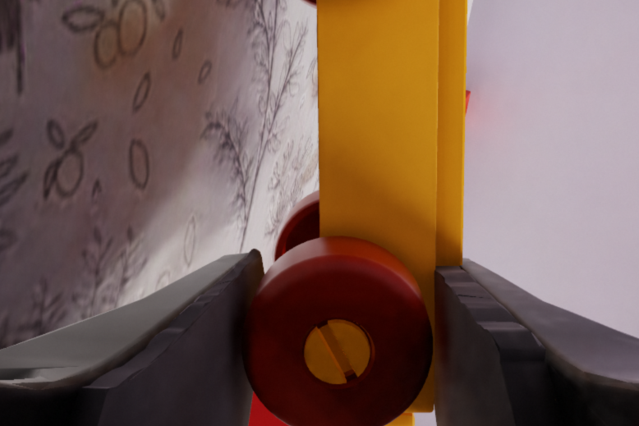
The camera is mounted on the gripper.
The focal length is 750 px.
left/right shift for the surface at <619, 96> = Right 16 centimetres.
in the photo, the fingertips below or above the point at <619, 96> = Below.
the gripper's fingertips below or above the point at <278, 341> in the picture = Above.
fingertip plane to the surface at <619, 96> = 28 centimetres.
